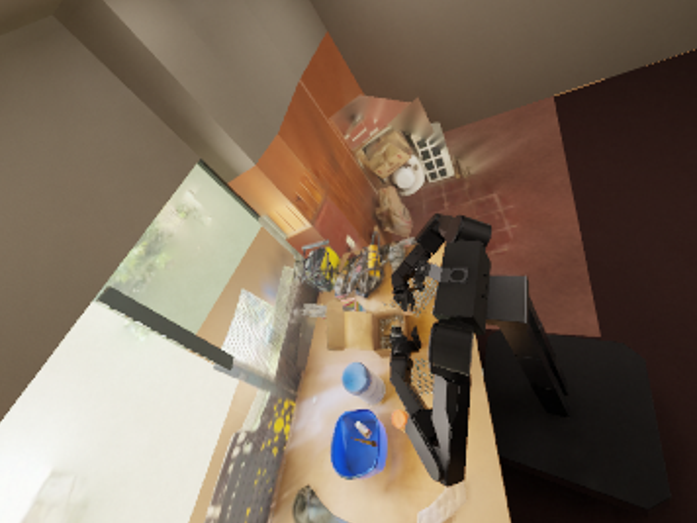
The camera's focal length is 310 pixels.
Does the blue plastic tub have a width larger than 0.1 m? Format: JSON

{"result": true}

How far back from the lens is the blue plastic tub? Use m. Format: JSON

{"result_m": 1.30}

